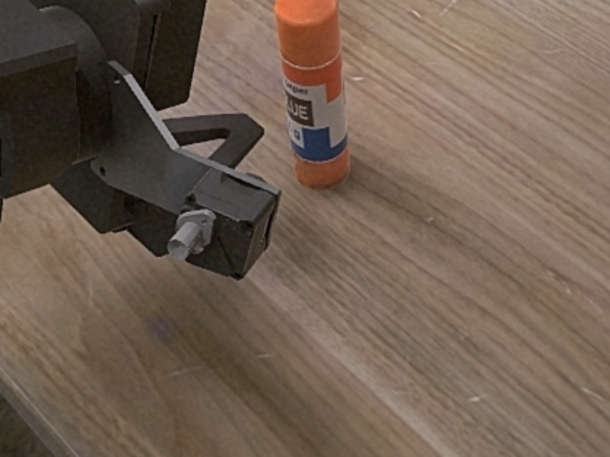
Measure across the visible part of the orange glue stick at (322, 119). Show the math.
Physical size ≈ 2.6 cm
Edge pixels: (288, 124), (347, 117)
Apparent size = √((347 − 288)² + (124 − 117)²) = 59 px
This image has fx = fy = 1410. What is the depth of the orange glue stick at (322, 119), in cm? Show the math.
Depth = focal length × physical size / apparent size = 1410 × 2.6 / 59 = 62.1 cm
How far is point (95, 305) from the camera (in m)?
0.616
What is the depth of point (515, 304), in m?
0.598
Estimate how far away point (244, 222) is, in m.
0.450
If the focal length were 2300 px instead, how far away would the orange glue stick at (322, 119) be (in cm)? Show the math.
Depth = focal length × physical size / apparent size = 2300 × 2.6 / 59 = 101.4 cm
